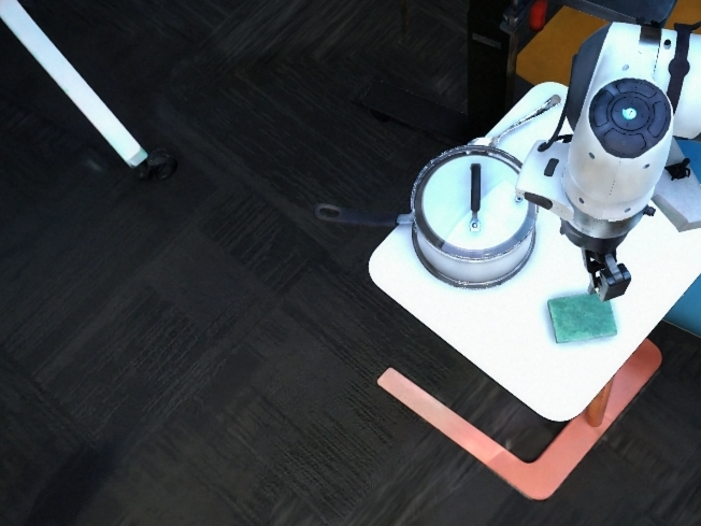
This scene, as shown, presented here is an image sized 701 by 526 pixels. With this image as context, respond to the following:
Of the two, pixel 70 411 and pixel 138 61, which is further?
pixel 138 61

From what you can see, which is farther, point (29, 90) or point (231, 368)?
point (29, 90)

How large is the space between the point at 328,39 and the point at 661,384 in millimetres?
1094

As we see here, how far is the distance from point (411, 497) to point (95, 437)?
657mm

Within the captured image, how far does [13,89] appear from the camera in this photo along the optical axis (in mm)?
2241

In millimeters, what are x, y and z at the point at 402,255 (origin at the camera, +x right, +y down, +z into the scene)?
(74, -11, 1298)

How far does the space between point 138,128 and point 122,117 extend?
53 mm

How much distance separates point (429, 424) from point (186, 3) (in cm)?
120.9

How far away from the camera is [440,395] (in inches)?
72.69

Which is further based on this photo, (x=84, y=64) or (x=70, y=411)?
(x=84, y=64)

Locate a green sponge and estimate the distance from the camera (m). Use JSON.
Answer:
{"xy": [576, 325], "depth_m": 1.212}

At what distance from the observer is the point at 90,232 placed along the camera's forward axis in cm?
207.0

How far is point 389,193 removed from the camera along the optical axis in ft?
6.65

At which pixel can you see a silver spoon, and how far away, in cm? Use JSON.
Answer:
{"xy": [558, 100], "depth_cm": 135.6}

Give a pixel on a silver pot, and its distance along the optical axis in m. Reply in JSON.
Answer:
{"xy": [496, 273], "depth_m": 1.241}

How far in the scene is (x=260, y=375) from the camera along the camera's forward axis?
1902mm

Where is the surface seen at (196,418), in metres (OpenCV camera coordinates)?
(-0.315, 0.318, 1.883)

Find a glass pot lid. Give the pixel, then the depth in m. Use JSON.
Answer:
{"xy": [485, 202], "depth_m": 1.185}

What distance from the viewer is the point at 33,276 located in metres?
2.04

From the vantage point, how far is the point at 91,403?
192.0cm

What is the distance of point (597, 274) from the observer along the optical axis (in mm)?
1254
